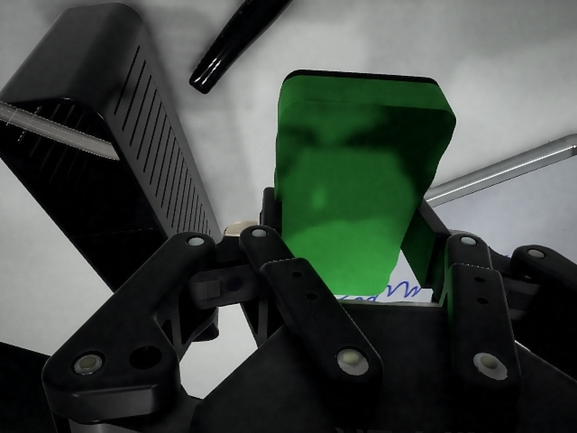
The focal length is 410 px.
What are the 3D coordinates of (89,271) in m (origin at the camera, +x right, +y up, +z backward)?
(-0.238, -0.066, -0.493)

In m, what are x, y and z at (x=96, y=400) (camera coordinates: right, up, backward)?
(-0.034, -0.033, -0.073)

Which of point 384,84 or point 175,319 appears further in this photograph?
point 384,84

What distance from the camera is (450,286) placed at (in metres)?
0.101

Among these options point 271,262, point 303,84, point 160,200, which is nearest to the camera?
point 271,262

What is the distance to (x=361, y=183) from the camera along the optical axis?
0.145 meters

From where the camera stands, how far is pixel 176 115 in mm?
321

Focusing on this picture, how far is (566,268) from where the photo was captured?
0.115 m

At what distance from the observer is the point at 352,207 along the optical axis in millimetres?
154

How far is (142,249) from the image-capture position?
337 mm

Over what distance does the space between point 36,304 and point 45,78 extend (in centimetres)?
44.8

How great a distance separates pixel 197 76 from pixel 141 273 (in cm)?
22.0

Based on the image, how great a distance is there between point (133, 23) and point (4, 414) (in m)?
0.855

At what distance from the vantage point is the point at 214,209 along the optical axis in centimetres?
41.3

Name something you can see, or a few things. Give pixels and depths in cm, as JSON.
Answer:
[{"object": "black spoon", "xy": [223, 59], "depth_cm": 28.2}, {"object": "green eraser", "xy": [352, 213], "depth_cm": 15.6}, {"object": "clear spoon", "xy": [91, 144], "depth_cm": 23.8}]

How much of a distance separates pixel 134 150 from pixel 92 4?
0.361ft

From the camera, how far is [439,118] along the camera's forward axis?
0.126 metres

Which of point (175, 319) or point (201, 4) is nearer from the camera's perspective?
point (175, 319)
